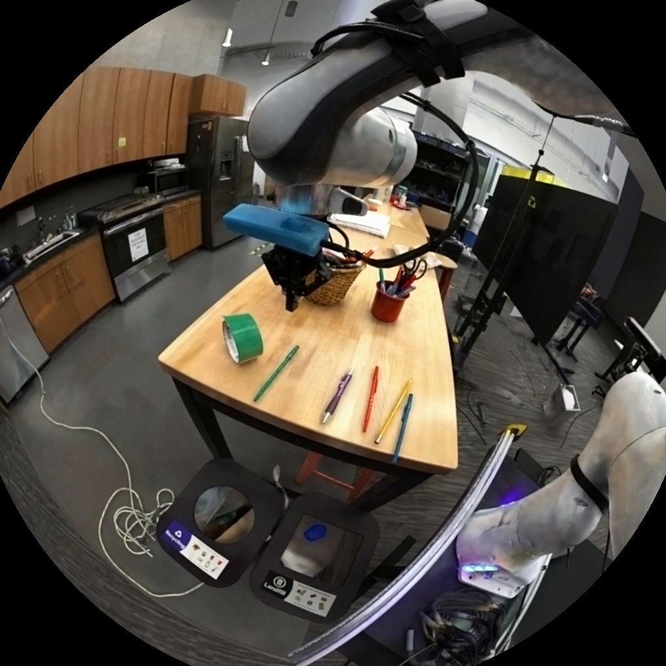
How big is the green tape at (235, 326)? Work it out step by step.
Actual size ≈ 8.4 cm
Edge pixels: (235, 314), (250, 359)
Apparent size = √((250 − 235)² + (359 − 314)²) = 47 px
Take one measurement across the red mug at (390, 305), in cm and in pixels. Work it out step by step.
Actual size ≈ 8.0 cm
Edge pixels: (373, 297), (401, 310)
Apparent size = √((401 − 373)² + (310 − 297)²) = 31 px
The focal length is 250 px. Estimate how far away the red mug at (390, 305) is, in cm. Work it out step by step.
Depth = focal length × actual size ÷ apparent size = 250 × 8.0 ÷ 31 = 64.5 cm
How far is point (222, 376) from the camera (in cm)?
41.4
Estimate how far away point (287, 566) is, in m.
0.600
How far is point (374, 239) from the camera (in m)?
1.177
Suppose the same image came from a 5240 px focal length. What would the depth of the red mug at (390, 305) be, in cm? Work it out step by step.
Depth = focal length × actual size ÷ apparent size = 5240 × 8.0 ÷ 31 = 1352.3 cm
